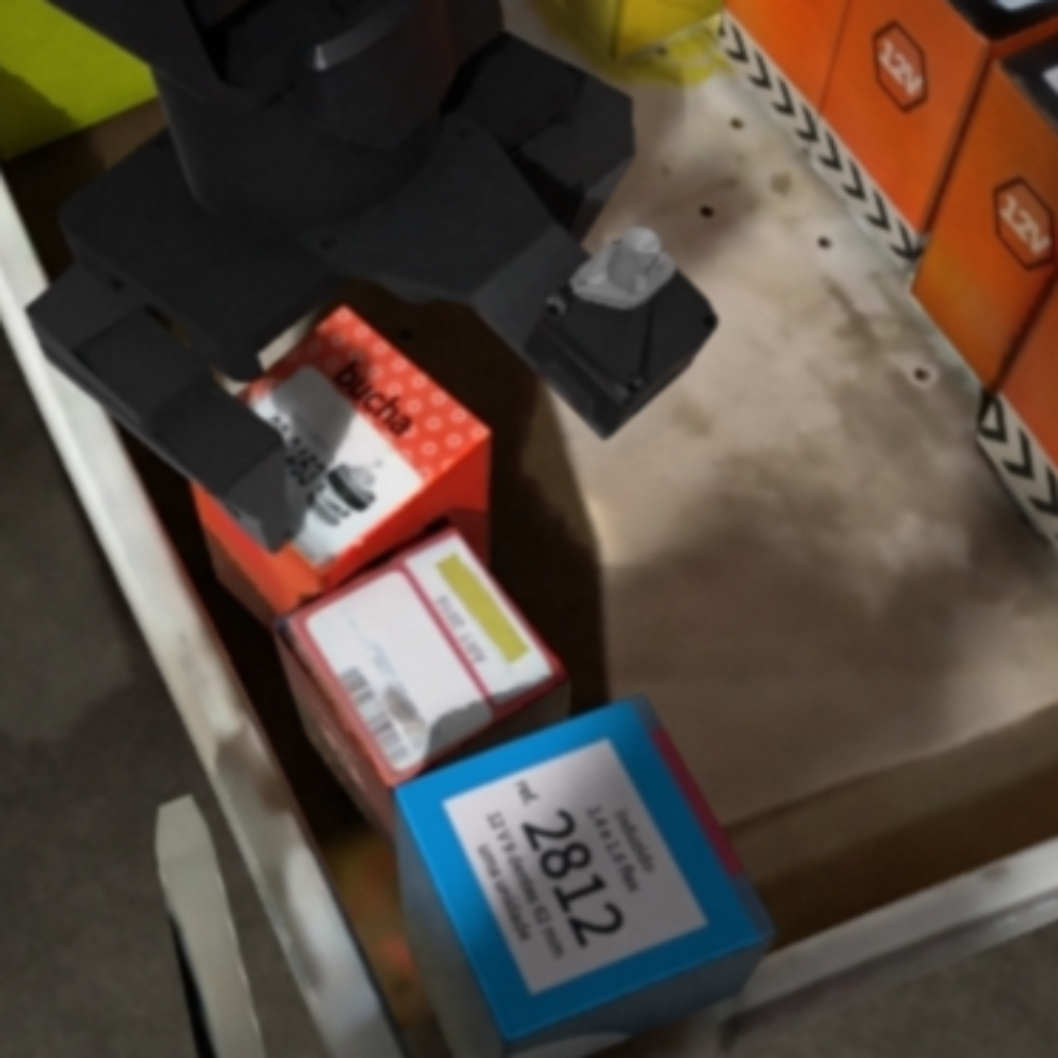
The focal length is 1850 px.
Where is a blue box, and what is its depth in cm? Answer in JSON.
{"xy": [509, 866], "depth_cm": 40.3}
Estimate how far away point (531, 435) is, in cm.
60.3
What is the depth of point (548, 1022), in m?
0.383
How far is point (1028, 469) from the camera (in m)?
0.558
